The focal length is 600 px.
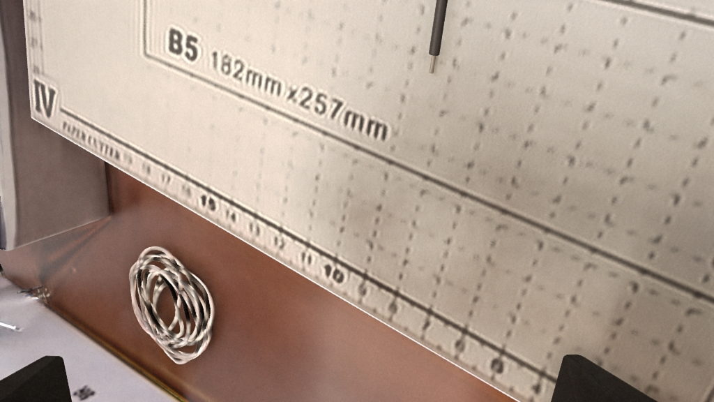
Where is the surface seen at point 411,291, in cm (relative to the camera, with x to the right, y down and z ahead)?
(1.4, 2.3, 15.4)

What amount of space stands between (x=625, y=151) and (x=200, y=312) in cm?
21.9

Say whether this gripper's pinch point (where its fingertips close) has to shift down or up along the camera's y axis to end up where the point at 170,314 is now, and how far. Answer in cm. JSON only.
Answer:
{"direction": "down", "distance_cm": 2.4}

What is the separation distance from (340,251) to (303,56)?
52mm

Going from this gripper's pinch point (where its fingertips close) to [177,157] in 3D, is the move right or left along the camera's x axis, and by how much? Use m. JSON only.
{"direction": "left", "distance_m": 0.050}

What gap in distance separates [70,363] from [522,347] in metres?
0.280

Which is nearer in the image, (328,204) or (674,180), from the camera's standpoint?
(674,180)

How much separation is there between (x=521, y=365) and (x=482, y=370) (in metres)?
0.011

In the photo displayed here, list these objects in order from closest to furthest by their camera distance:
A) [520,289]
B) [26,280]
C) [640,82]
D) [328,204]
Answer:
1. [640,82]
2. [520,289]
3. [328,204]
4. [26,280]

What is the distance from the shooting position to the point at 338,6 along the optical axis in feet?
0.466

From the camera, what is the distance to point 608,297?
0.410 feet

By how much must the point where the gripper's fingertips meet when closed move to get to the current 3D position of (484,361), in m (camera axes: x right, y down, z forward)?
(0.039, 0.006, 0.037)

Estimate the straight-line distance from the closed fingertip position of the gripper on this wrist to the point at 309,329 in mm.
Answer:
136

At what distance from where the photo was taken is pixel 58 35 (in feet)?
0.697

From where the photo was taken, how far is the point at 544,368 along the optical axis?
0.138m

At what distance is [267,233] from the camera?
17.9 cm

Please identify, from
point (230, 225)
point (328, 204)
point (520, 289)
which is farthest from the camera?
point (230, 225)

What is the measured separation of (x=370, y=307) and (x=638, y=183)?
7.7 centimetres

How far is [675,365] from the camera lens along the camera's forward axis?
0.121m

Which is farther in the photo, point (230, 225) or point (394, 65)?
point (230, 225)

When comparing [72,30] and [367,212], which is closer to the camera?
[367,212]

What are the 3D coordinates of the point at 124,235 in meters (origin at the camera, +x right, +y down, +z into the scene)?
(-0.117, 0.017, 0.304)

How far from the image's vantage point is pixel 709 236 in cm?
11.1

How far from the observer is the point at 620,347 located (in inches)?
4.98

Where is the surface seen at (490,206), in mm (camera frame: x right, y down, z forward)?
(30, 1, 134)

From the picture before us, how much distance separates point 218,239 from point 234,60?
4.50 inches

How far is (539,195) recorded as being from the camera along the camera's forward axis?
127 mm
